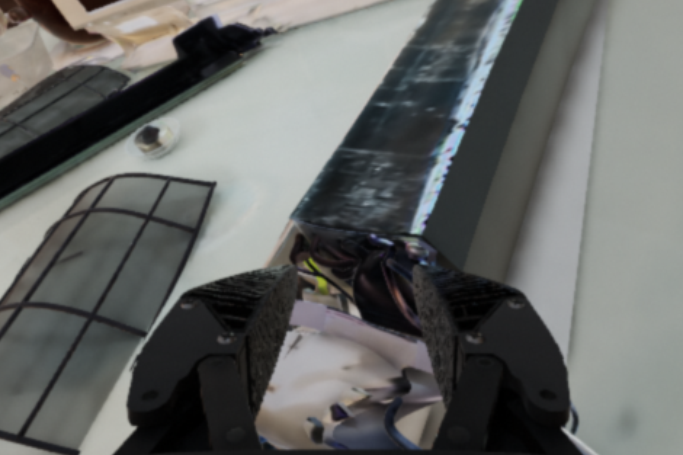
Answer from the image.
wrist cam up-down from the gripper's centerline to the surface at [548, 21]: up: 13.5 cm
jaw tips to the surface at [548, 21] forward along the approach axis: 30.7 cm
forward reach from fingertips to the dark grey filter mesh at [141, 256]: 30.2 cm
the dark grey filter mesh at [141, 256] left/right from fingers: left: 23.3 cm
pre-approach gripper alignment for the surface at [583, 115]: right: 24.3 cm, then up: 4.1 cm
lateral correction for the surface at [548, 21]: right
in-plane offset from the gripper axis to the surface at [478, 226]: right: 8.4 cm, then down: 2.1 cm
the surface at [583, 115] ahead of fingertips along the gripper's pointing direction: 34.3 cm
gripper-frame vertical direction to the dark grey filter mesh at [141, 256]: down
